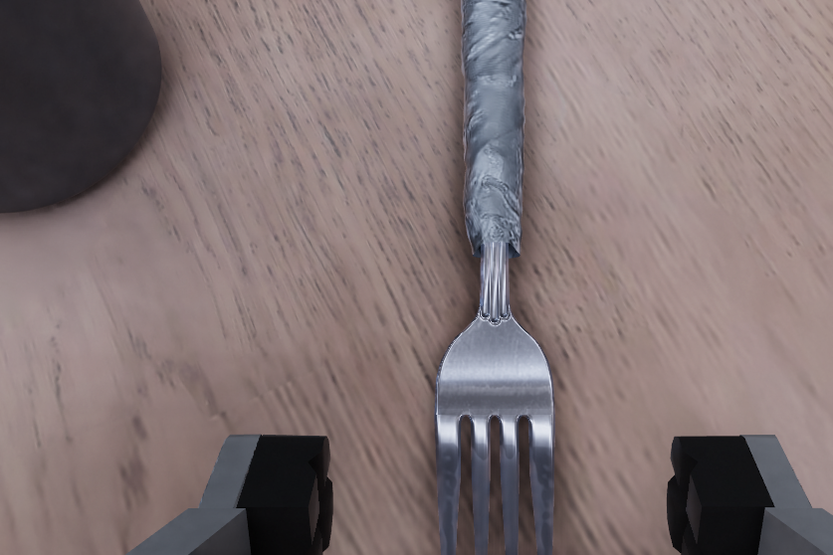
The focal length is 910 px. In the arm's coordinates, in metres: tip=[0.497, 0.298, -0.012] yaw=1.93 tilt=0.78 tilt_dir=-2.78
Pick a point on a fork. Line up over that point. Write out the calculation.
Fork: pixel (497, 379)
Spot straight below the gripper: (493, 488)
Gap right in the image ≈ 0.001 m
Gap up in the image ≈ 0.023 m
Image right, in the arm's axes = (cos(yaw), sin(yaw)) = (cos(1.93), sin(1.93)) = (-0.352, 0.936)
Image up, in the arm's axes = (-sin(yaw), cos(yaw)) = (-0.936, -0.352)
Move = gap right × image right + gap up × image up = 0.001 × (-0.352, 0.936) + 0.023 × (-0.936, -0.352) = (-0.022, -0.007) m
New position = tip + move = (0.497, 0.298) + (-0.022, -0.007) = (0.475, 0.291) m
Length of the move = √((-0.022)² + (-0.007)²) = 0.023 m
Lined up before moving (within 0.02 m)? 0.023 ≥ 0.02, so no
